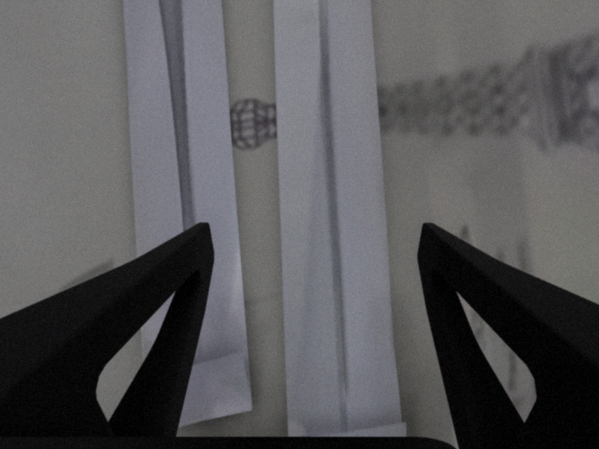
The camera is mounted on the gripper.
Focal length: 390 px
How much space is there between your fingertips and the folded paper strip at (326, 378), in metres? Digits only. 0.087
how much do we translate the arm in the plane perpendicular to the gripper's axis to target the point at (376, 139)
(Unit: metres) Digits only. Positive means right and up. [0.028, 0.003]
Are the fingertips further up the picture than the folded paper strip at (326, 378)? yes
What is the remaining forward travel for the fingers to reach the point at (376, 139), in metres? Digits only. 0.069
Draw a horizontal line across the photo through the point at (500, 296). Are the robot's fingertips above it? yes
